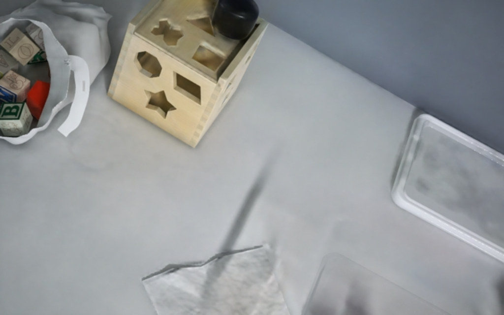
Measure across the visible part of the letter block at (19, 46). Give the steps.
True size ~ 4.2 cm
Opposite edges: (8, 35), (31, 58)
Size in pixels = sqrt((31 - 8)**2 + (58 - 35)**2) = 33 px
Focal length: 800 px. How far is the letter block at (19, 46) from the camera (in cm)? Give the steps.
Depth = focal length * true size / size in pixels = 800 * 4.2 / 33 = 101.8 cm
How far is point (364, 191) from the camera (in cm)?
114.3
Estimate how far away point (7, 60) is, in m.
1.02
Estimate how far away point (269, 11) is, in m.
1.27
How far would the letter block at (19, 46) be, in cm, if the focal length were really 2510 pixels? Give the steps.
Depth = focal length * true size / size in pixels = 2510 * 4.2 / 33 = 319.5 cm
